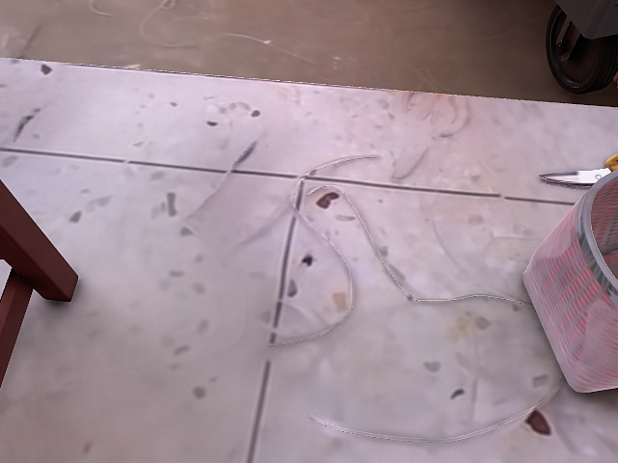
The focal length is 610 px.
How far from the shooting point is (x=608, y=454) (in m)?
0.693

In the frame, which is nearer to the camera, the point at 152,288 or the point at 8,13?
the point at 152,288

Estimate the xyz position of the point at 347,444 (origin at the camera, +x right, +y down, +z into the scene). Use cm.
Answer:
(4.4, 24.5, 70.1)

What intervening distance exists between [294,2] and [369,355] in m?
0.792

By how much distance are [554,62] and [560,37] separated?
2.80 inches

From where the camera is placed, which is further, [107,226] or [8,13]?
[8,13]

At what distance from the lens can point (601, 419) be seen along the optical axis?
0.715 m

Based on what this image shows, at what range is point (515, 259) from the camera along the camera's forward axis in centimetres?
83.1

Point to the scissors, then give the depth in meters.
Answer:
(587,181), 0.894 meters

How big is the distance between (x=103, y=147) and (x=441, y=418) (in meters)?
0.626

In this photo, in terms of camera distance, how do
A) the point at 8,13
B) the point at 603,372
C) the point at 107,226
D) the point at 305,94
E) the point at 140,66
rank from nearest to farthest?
the point at 603,372 < the point at 107,226 < the point at 305,94 < the point at 140,66 < the point at 8,13

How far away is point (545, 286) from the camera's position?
73.0cm

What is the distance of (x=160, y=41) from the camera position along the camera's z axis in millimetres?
1175

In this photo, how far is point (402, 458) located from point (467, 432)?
8.4 centimetres

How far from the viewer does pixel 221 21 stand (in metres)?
1.207

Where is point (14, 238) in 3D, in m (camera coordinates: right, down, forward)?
(-0.303, 0.007, 0.634)

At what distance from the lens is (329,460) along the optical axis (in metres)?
0.691

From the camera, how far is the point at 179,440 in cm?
70.4
